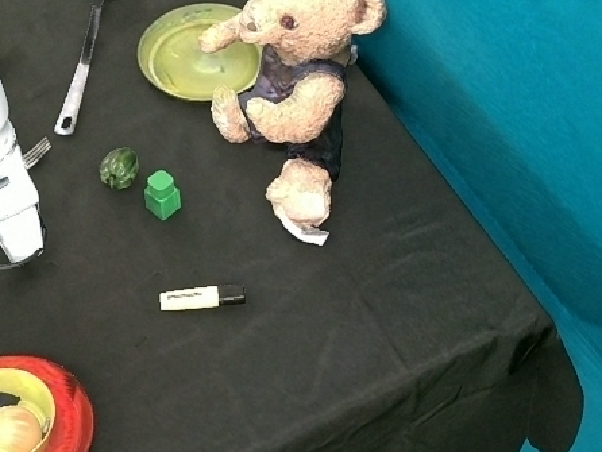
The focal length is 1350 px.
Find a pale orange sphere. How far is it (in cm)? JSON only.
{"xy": [10, 440], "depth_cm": 143.1}
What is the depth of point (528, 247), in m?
1.66
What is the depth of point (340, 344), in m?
1.59
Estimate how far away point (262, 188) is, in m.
1.74
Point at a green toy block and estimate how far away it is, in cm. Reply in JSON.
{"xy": [166, 200], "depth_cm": 168.3}
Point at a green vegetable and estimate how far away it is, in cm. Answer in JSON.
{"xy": [118, 165], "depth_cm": 170.6}
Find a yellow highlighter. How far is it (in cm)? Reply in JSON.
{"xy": [196, 294], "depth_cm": 161.5}
